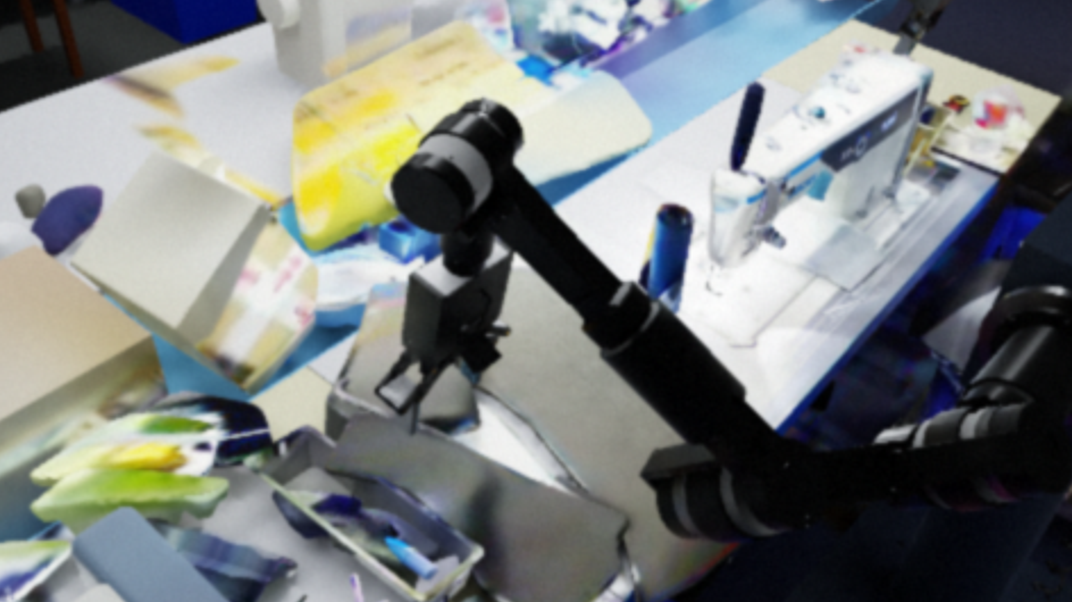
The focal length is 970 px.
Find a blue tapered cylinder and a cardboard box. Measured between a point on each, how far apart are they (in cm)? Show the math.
Blue tapered cylinder: at (664, 266), depth ≈ 140.6 cm
Cardboard box: at (250, 321), depth ≈ 123.9 cm
Difference across the image ≈ 54.1 cm
Depth difference = 140.6 - 123.9 = 16.7 cm
Total distance = sqrt(difference across the image^2 + depth difference^2) = sqrt(54.1^2 + 16.7^2) = 56.6 cm
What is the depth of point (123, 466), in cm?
105.9
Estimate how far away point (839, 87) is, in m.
1.60
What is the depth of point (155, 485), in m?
1.04
